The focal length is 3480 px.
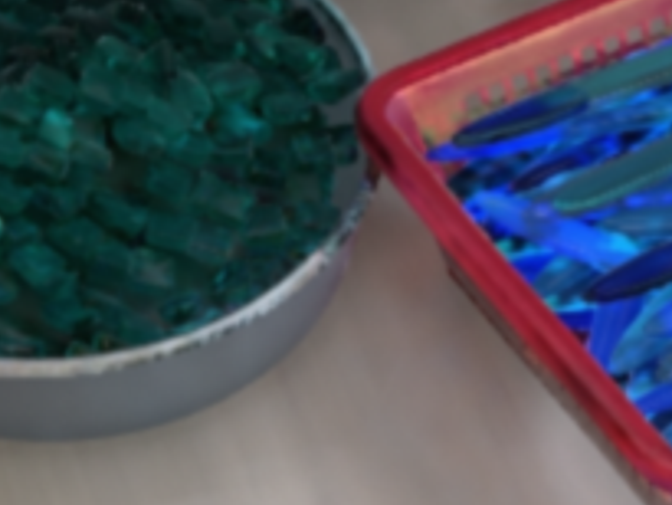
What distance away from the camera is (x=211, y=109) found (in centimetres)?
125.9

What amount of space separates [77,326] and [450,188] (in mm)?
141

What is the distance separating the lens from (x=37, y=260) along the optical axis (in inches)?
47.53

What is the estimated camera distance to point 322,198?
126.7 centimetres

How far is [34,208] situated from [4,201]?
0.064 ft

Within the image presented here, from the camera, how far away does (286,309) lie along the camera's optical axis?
1216mm

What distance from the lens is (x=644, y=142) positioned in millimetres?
1246

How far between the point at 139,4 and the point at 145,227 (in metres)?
0.106

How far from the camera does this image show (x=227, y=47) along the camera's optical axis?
129.3 cm

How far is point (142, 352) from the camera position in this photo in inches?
46.36

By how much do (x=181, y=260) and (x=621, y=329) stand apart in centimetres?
16.4

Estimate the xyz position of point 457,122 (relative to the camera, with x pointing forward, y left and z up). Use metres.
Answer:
(1.263, -0.044, 0.047)

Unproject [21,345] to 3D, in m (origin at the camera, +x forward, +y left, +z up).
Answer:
(1.200, 0.109, -0.032)

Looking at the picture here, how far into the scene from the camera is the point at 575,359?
1143 mm

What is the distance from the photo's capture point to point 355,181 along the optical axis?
4.233 ft

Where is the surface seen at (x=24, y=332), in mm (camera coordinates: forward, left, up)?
(1213, 109, -28)
